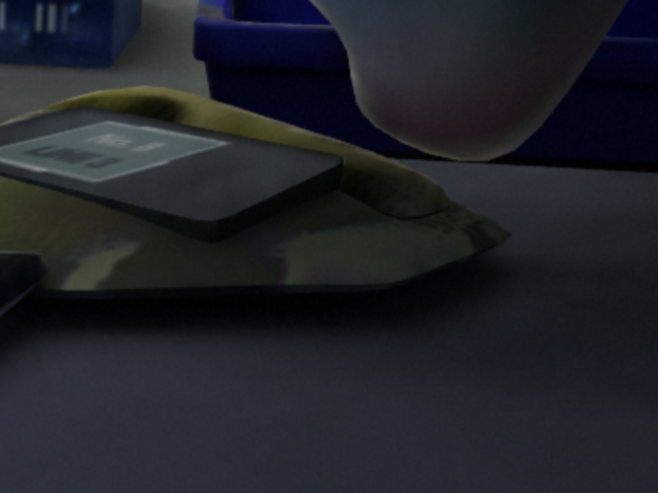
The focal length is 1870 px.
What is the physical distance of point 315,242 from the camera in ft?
1.778

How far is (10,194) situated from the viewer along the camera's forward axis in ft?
1.901

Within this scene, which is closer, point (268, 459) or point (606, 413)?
point (268, 459)

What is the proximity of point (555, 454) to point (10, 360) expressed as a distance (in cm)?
14.6

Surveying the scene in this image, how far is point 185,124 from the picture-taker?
2.217ft

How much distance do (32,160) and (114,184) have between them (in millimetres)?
47

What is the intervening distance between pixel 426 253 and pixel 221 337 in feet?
0.224

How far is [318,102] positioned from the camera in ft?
4.818

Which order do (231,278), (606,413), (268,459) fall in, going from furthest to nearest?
(231,278) > (606,413) > (268,459)

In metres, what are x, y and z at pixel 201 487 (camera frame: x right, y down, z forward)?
(-0.029, 0.055, 0.429)

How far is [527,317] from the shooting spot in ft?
1.799

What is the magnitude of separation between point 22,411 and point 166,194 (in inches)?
4.70

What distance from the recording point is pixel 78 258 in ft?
1.722

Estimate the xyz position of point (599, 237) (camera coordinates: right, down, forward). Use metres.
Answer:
(0.090, -0.003, 0.627)

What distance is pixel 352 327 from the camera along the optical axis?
0.533 meters

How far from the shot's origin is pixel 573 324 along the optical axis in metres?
0.545

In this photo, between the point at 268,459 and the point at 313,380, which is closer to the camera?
the point at 268,459
